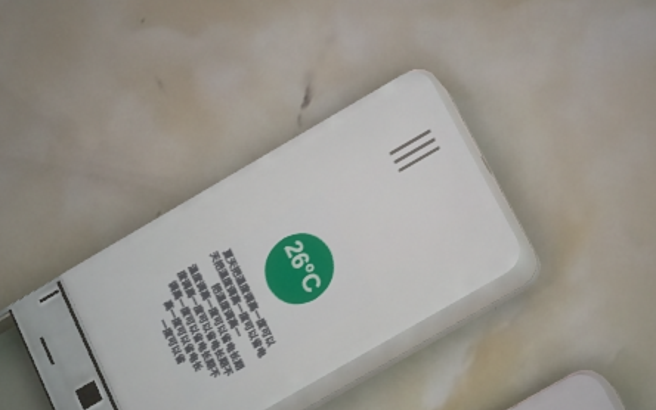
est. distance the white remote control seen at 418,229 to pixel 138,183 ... 77 millimeters.
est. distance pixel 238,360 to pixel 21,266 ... 69 millimeters.
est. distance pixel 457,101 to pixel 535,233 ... 36 millimeters.
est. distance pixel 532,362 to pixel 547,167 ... 43 millimeters.
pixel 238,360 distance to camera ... 474 millimeters.
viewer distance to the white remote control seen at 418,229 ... 469 millimeters.
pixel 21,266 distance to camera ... 515 millimeters.
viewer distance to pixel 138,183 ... 511 millimeters.
